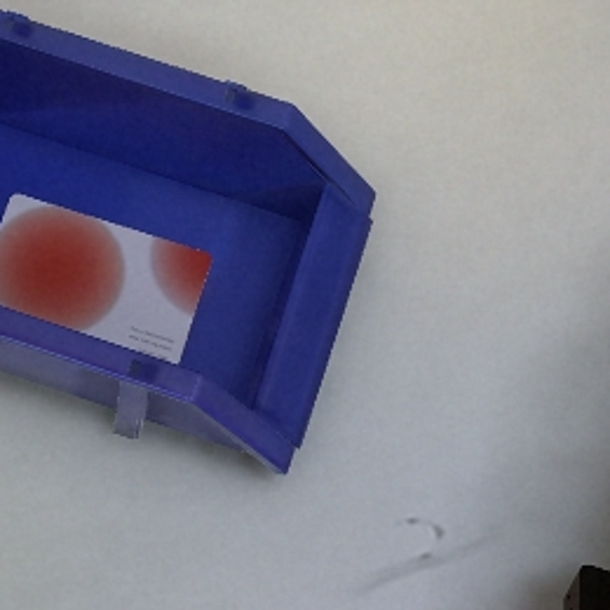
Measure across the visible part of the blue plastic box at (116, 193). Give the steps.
True span ≈ 13.1 cm
Opposite edges: (51, 389), (160, 61)
Span in pixels = √((160 - 51)² + (389 - 61)²) = 346 px
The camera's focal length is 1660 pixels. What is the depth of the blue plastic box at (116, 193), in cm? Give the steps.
Depth = focal length × true span / span in pixels = 1660 × 13.1 / 346 = 62.8 cm
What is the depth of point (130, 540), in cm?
63.9
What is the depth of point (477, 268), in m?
0.681
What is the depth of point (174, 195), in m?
0.680
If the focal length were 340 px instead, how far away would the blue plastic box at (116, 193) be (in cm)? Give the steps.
Depth = focal length × true span / span in pixels = 340 × 13.1 / 346 = 12.9 cm
